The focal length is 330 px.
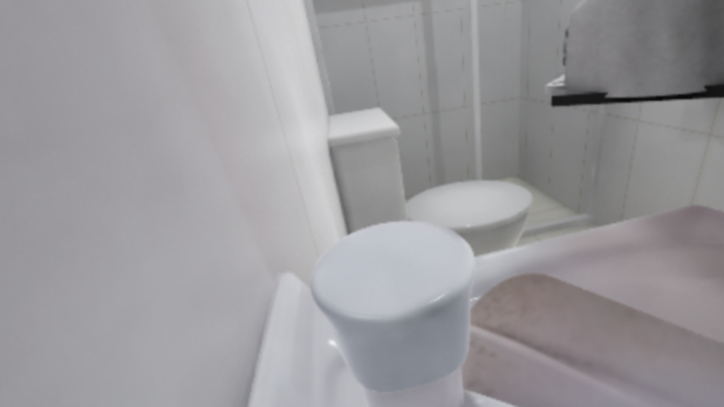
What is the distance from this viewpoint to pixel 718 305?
138 millimetres

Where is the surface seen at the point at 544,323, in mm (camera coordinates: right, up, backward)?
(74, -48, -123)

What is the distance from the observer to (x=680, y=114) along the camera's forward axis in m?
1.022

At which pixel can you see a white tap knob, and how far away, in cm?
[424,298], 6.4 cm

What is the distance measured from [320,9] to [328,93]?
848mm

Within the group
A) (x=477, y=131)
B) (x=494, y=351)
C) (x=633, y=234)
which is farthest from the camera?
(x=477, y=131)

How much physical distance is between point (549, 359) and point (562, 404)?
16mm

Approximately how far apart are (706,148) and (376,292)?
146.7cm

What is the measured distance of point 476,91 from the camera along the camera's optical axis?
127.6 centimetres

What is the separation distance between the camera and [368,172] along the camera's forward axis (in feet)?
2.928

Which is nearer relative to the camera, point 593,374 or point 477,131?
point 593,374

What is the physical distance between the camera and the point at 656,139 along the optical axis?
3.698ft

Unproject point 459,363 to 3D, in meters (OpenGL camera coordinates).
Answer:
(0.024, -0.037, -0.074)

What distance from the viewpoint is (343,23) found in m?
1.830

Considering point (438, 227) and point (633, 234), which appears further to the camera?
point (633, 234)

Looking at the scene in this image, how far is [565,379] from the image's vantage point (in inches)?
4.11

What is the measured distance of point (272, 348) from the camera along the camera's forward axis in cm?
13.9

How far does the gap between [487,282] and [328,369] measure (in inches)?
3.82
